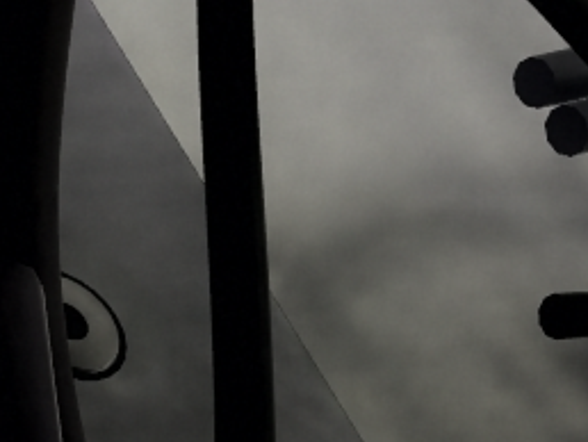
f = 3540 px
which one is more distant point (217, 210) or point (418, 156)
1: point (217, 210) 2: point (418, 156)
2
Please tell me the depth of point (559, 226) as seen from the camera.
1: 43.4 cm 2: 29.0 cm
1
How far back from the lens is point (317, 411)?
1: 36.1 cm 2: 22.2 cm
1
